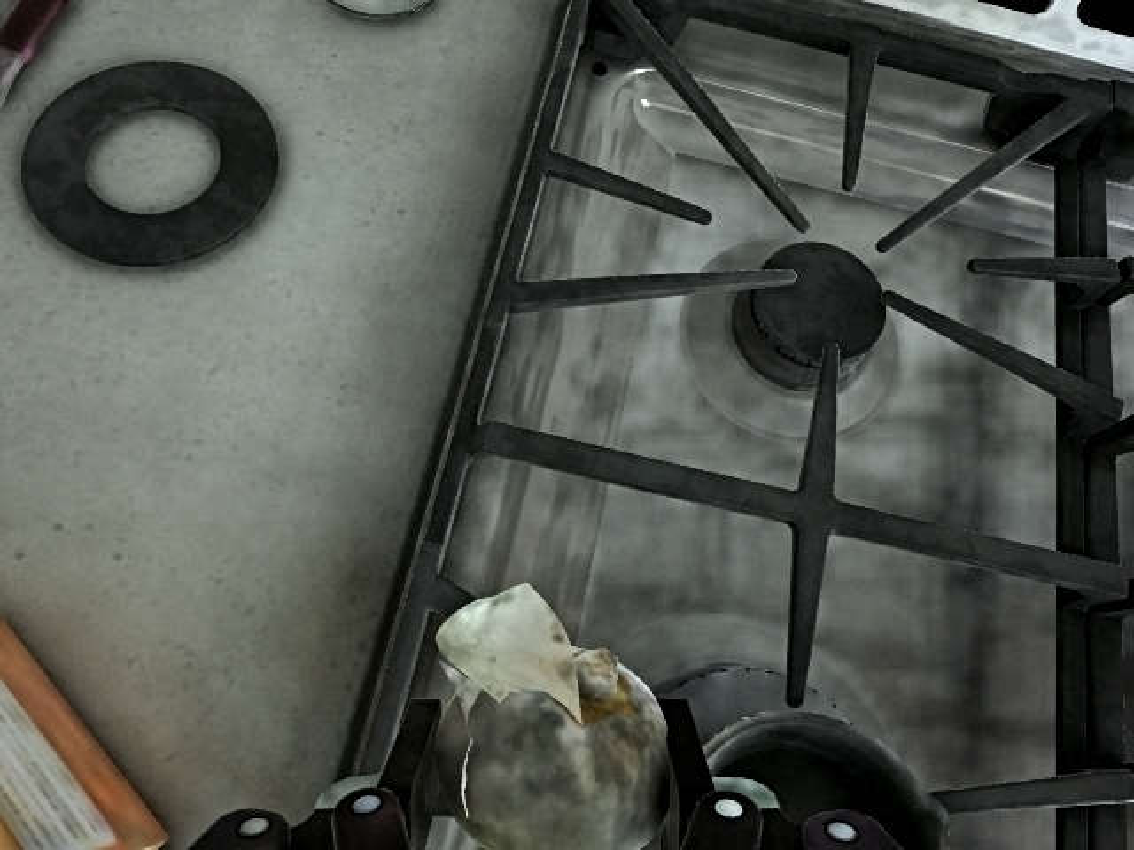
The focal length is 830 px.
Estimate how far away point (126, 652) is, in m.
0.322
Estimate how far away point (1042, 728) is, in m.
0.380
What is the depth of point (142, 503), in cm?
34.2
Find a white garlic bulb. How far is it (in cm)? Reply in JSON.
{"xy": [546, 742], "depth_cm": 15.8}
